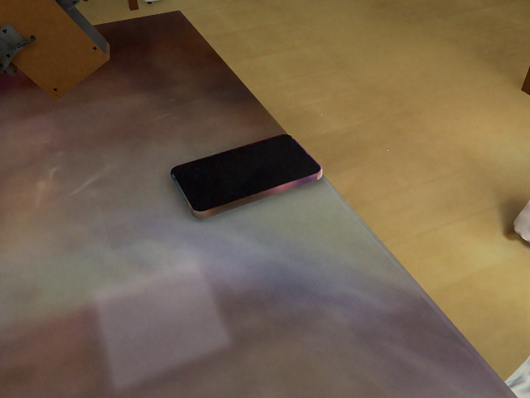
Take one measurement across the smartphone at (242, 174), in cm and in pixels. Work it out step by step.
Physical size: about 15.8 cm
Opposite edges: (180, 195), (308, 153)
Apparent size = sqrt((308 - 180)^2 + (195 - 153)^2) = 135 px
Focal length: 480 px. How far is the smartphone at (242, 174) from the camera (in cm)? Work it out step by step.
Depth = focal length * physical size / apparent size = 480 * 15.8 / 135 = 56.2 cm
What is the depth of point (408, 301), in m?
0.417
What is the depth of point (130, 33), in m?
0.876
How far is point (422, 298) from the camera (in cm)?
42.0
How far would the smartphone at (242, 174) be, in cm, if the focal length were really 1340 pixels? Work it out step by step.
Depth = focal length * physical size / apparent size = 1340 * 15.8 / 135 = 156.8 cm
